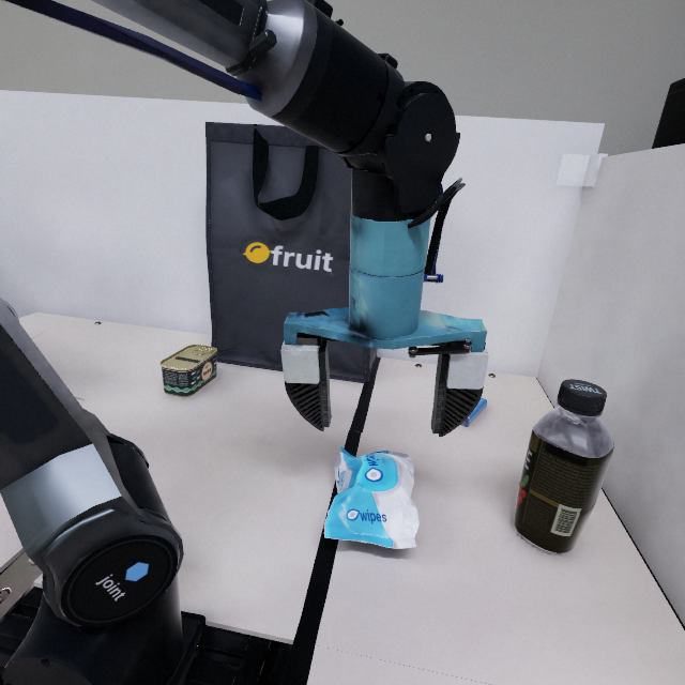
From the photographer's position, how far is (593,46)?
134.0 centimetres

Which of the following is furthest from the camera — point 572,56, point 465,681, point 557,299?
point 572,56

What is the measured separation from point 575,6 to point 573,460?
5.049ft

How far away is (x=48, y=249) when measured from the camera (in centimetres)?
93.0

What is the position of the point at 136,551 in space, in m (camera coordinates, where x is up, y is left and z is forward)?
(-0.105, 0.103, 0.217)

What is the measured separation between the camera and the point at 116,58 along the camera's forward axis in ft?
5.189

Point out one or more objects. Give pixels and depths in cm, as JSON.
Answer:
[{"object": "dark bottle", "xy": [584, 447], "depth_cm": 38.6}]

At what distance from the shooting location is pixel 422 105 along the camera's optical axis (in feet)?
0.819

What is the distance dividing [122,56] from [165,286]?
3.976 ft

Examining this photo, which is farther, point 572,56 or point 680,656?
point 572,56

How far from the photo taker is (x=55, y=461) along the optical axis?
20.7cm

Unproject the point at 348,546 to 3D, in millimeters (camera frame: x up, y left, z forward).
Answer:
(-197, -6, 420)

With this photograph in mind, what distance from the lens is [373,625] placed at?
347mm

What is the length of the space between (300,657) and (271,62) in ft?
1.255

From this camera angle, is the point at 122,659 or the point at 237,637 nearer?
the point at 122,659

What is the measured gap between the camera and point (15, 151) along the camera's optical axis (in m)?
0.869

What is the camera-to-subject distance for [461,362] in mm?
354

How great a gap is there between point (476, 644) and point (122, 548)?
0.923ft
